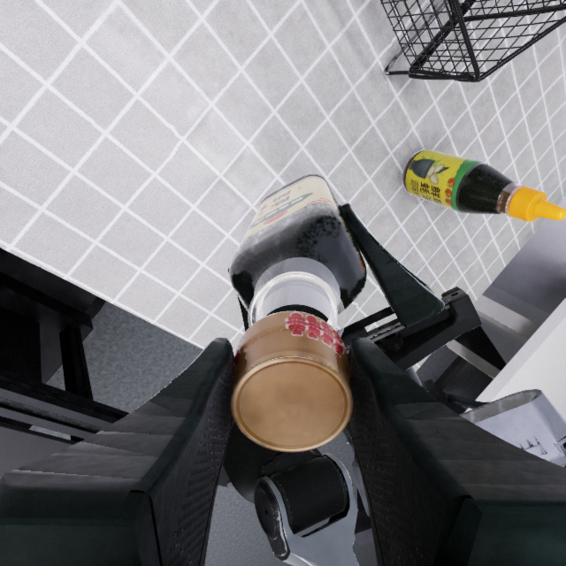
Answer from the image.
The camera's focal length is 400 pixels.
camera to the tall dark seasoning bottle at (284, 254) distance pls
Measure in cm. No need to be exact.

17

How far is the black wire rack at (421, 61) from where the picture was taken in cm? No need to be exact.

38

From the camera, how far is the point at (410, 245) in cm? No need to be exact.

55

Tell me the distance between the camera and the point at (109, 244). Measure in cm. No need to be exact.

35

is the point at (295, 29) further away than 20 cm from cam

Yes.

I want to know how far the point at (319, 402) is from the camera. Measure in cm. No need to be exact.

10

